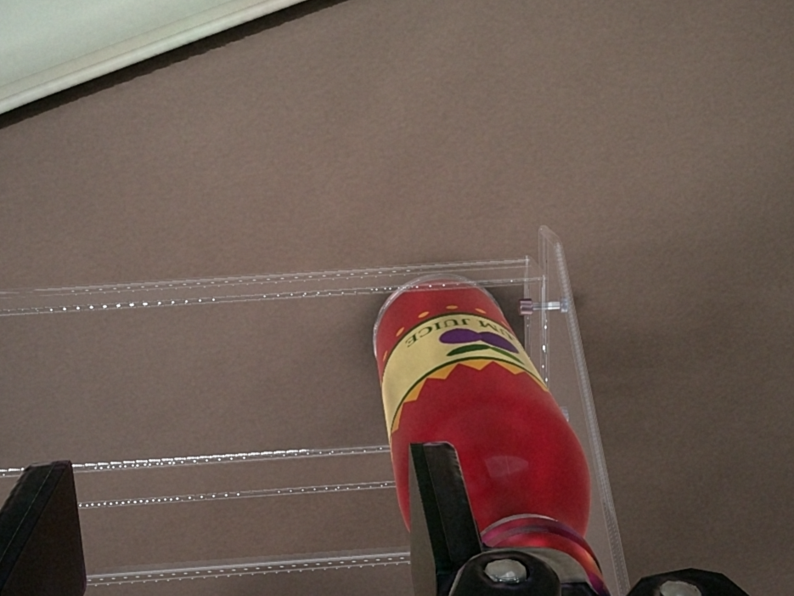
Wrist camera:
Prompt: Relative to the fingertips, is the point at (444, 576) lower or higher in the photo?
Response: The point at (444, 576) is lower in the photo.

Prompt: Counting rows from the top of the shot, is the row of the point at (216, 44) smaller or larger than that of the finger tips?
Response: The row number is smaller for the point at (216, 44).

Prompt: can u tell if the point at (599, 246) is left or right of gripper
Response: Right.

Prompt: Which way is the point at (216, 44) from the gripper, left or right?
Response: The answer is left.

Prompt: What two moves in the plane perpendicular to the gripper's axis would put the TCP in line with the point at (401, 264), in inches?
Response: Move 1.8 inches right and 0.5 inches down.

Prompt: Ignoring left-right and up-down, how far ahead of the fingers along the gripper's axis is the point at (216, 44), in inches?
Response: Estimated 8.2 inches.

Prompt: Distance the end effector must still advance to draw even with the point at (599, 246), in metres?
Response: Still 0.205 metres.

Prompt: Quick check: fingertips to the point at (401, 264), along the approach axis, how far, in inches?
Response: The point at (401, 264) is 8.2 inches ahead.

